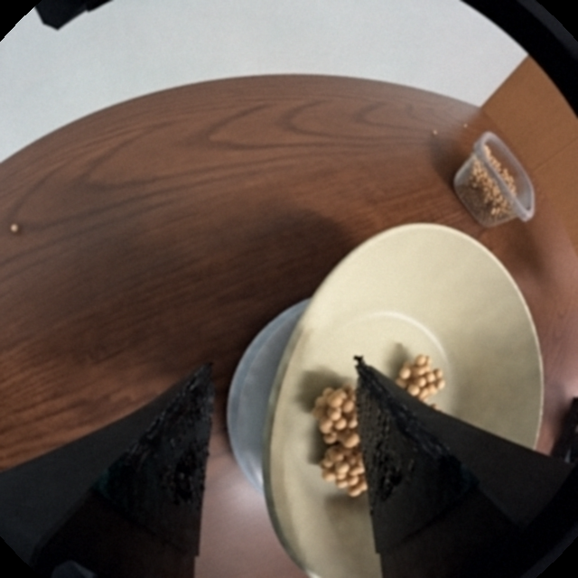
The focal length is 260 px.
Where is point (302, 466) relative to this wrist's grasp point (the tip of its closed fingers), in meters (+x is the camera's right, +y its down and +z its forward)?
(0.009, 0.058, 0.026)

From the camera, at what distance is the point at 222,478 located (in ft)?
0.438

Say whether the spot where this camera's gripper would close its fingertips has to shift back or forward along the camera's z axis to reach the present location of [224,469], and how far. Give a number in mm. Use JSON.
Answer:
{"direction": "forward", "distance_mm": 50}

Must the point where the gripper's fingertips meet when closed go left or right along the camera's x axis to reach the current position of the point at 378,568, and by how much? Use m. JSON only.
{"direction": "right", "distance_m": 0.041}

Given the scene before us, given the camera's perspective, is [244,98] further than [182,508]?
Yes

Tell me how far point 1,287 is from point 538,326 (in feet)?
2.116

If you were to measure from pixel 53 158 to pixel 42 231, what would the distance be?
8.6 cm

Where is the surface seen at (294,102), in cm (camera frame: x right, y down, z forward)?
(0.7, -21.6, 25.1)

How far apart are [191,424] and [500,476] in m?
0.071

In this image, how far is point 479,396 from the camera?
13.4cm

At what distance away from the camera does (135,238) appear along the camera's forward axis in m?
0.162

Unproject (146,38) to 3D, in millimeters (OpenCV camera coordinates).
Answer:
(-137, -241, 141)

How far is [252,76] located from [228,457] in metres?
0.390

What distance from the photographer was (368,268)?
107 millimetres

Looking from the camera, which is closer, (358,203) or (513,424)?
(513,424)

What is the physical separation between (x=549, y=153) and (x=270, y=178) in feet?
2.953

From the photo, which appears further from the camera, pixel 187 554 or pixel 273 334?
pixel 273 334

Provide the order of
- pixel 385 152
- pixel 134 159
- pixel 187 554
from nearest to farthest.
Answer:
pixel 187 554, pixel 134 159, pixel 385 152

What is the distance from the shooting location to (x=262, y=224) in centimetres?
19.2

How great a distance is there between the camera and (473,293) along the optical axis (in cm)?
12.8

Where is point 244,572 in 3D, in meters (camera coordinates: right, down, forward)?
(-0.033, 0.209, 0.109)

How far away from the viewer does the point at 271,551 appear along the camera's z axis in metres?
0.121

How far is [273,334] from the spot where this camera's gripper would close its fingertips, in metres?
0.051

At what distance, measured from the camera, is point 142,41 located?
14.2cm

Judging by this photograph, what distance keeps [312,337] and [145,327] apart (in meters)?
0.106

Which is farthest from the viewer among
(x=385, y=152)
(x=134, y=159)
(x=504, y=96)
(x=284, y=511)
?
(x=504, y=96)

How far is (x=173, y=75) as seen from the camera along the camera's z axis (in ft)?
0.660
